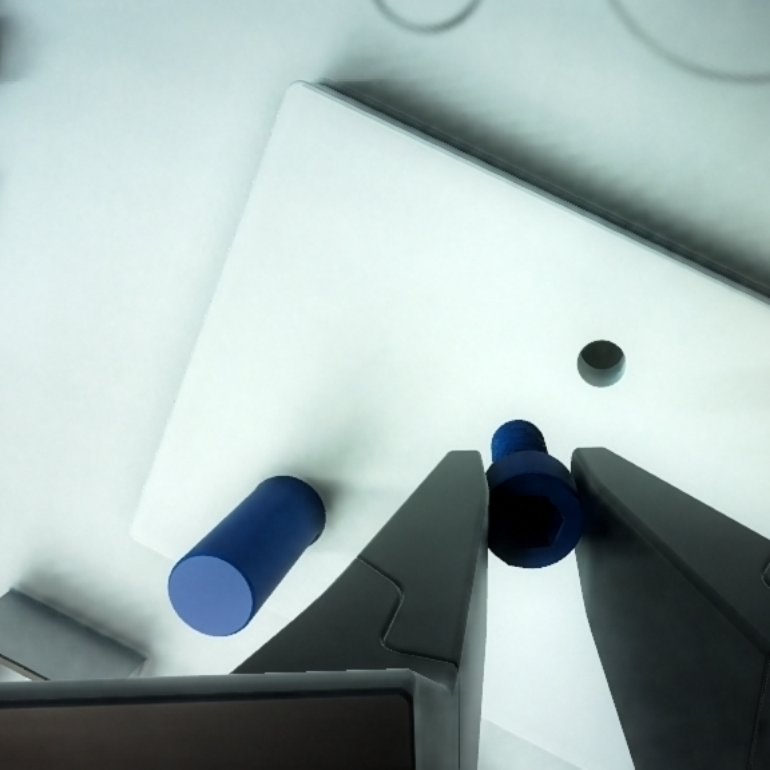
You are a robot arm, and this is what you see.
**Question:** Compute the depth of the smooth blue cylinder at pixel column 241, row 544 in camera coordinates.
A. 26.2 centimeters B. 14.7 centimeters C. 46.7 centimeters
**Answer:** B

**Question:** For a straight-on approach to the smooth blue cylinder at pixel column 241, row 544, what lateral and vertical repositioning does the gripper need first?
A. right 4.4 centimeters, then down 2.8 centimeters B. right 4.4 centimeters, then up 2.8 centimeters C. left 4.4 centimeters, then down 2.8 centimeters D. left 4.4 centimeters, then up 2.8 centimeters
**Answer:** C

